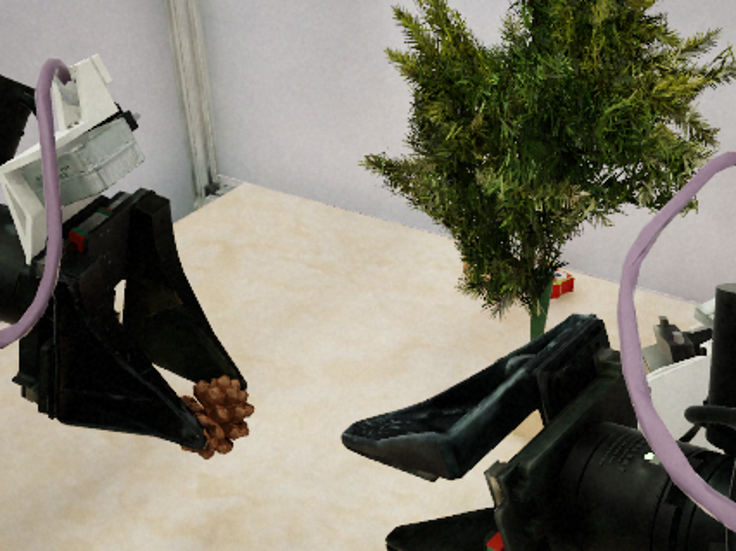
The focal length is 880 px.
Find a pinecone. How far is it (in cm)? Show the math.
Location: (222, 429)
Edges: (216, 378), (219, 452)
Span in pixels = sqrt((219 - 216)^2 + (452 - 378)^2) = 74 px
True span ≈ 4.2 cm
Distance from the camera = focal length * true span / span in pixels = 880 * 4.2 / 74 = 49.9 cm
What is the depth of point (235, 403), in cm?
49.9
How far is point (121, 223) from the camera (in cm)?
45.9
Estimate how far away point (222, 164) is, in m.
1.16
